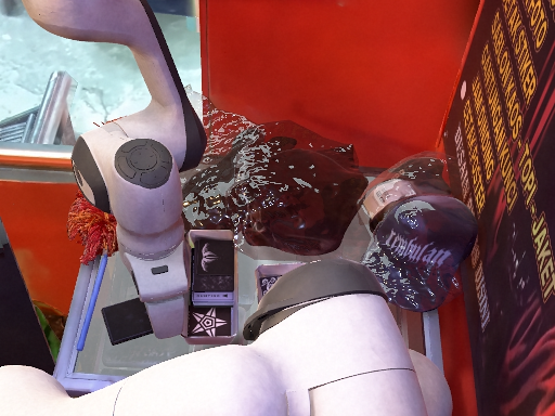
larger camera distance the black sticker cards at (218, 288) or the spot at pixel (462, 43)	the spot at pixel (462, 43)
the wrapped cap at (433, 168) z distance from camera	1.30 meters
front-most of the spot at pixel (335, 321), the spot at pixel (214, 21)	the spot at pixel (335, 321)
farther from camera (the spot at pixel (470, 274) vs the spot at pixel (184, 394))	the spot at pixel (470, 274)
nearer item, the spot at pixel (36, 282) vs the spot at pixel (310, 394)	the spot at pixel (310, 394)
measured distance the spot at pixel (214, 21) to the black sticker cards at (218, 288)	0.56 meters
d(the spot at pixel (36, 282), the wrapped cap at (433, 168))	1.31 meters
